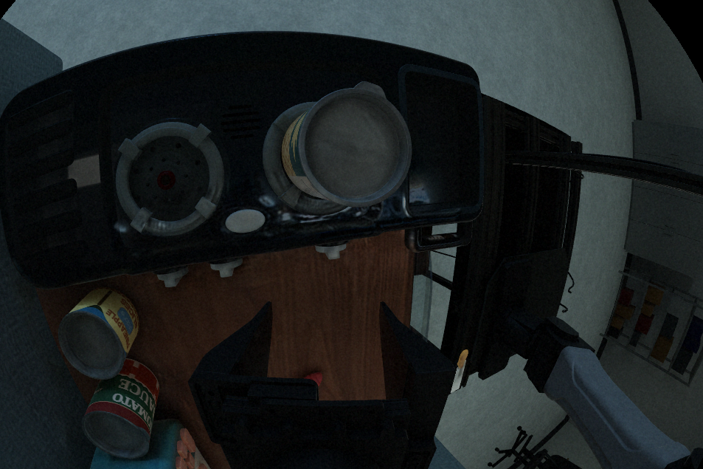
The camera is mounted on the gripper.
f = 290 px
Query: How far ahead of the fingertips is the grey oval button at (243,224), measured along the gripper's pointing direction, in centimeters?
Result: 1.9 centimeters along the approach axis.
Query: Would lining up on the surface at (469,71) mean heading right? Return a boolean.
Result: true
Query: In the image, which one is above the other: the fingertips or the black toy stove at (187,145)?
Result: In the image, the black toy stove at (187,145) is above the fingertips.
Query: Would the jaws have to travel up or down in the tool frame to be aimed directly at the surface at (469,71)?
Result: In the gripper's own frame, the vertical direction toward the surface at (469,71) is up.
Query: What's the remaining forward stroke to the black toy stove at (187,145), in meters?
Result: Roughly 0.009 meters ahead of the tips.
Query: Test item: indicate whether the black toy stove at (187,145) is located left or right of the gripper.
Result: My answer: left.
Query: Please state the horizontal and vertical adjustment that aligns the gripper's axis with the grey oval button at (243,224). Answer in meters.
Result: The gripper should go 0.058 meters left and 0.056 meters up.
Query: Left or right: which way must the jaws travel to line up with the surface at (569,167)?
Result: Right, that's it.
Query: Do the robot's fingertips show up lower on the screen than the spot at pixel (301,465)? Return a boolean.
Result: False.
